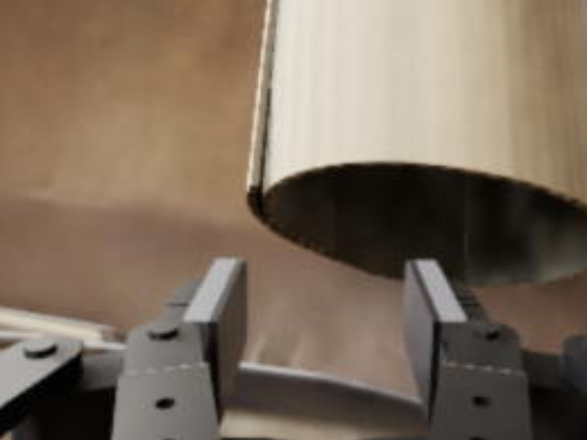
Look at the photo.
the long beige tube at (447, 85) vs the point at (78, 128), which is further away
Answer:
the point at (78, 128)
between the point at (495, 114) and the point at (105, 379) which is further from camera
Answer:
the point at (495, 114)
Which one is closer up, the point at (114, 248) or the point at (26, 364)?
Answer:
the point at (26, 364)
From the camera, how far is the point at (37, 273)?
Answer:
approximately 0.27 meters
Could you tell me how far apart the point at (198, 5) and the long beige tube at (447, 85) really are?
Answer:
approximately 0.19 meters
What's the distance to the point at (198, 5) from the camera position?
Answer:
approximately 0.32 meters
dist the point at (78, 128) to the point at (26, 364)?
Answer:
approximately 0.21 meters
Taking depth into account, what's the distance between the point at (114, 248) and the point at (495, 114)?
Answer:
approximately 0.18 meters
